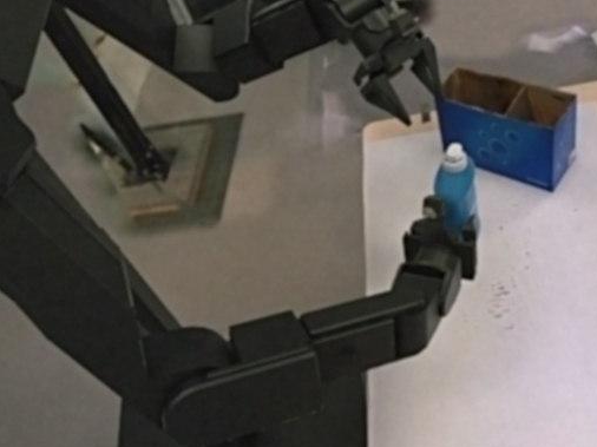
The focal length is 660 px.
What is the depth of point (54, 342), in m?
0.604
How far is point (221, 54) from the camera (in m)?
1.014
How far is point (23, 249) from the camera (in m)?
0.561
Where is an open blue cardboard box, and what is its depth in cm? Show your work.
Pixel: (489, 133)
Edge pixels: (436, 112), (575, 146)
Size in pixels = √((575 − 436)² + (146 − 112)²) = 143 px
True size ≈ 26.9 cm
Distance from the camera = focal length × true size ÷ size in pixels = 660 × 26.9 ÷ 143 = 124.2 cm
